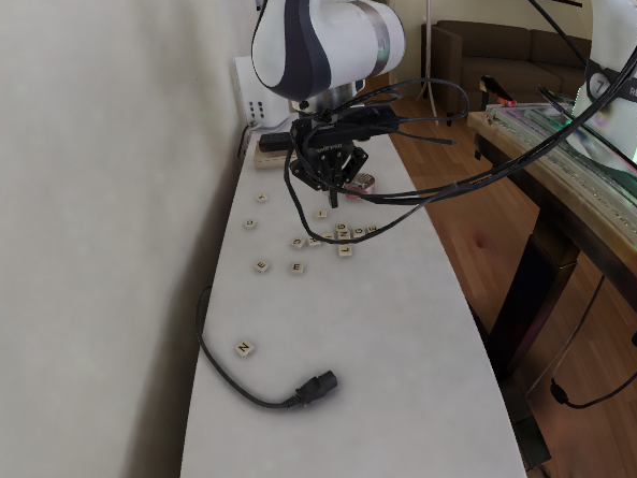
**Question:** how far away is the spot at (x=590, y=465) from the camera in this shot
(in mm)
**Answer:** Approx. 664 millimeters

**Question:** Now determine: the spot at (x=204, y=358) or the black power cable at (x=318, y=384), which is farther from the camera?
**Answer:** The spot at (x=204, y=358)

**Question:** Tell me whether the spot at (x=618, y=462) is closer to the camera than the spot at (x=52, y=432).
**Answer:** No

